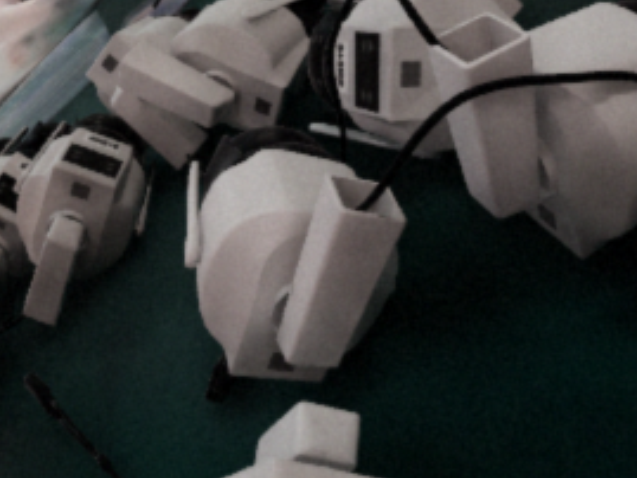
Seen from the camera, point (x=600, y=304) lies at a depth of 14.2 inches.
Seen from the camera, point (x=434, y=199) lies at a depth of 19.1 inches.
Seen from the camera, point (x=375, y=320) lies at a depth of 17.4 inches.
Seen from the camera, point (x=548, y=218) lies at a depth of 15.1 inches.
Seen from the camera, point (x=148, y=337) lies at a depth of 22.2 inches.
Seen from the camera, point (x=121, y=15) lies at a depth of 50.2 inches.
